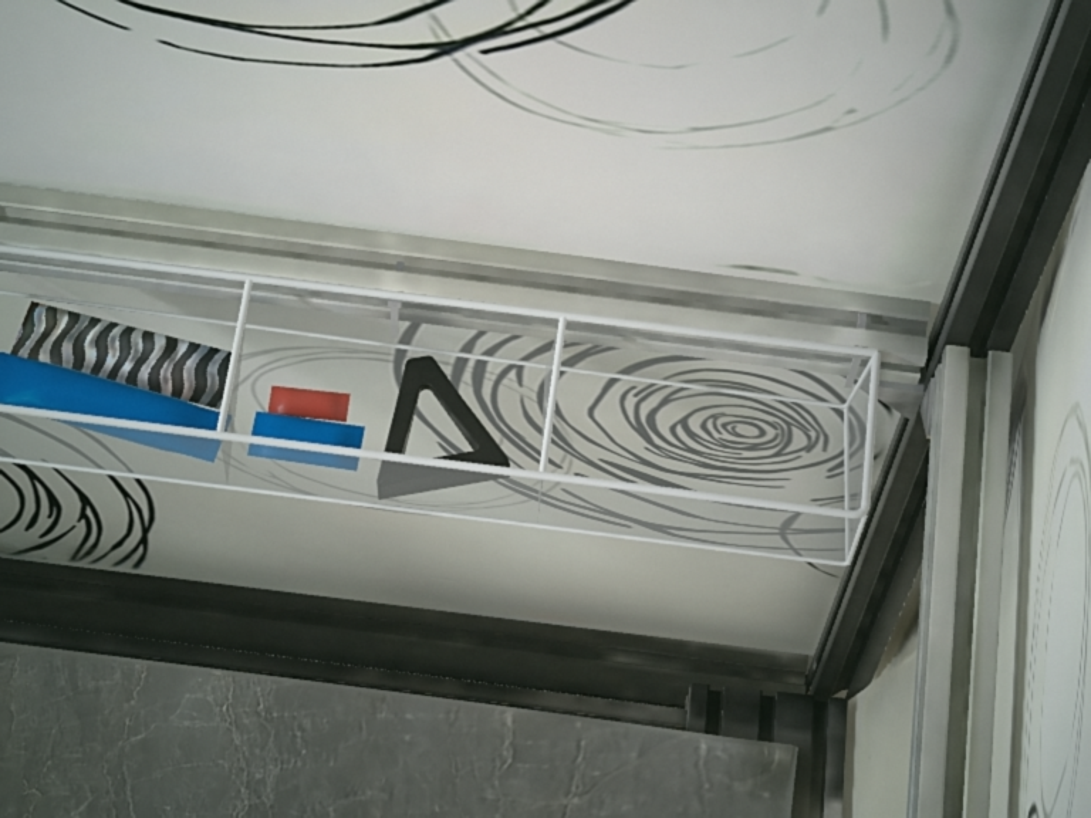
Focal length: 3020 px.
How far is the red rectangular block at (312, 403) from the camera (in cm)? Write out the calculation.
Actual span ≈ 3.6 cm
Endpoints: (270, 399), (347, 408)
Apparent span = sqrt((347 - 270)^2 + (408 - 399)^2) = 78 px
Depth = focal length * actual span / apparent span = 3020 * 3.6 / 78 = 139.4 cm
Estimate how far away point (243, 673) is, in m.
1.684
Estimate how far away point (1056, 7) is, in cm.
111.9
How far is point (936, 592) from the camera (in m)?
1.271
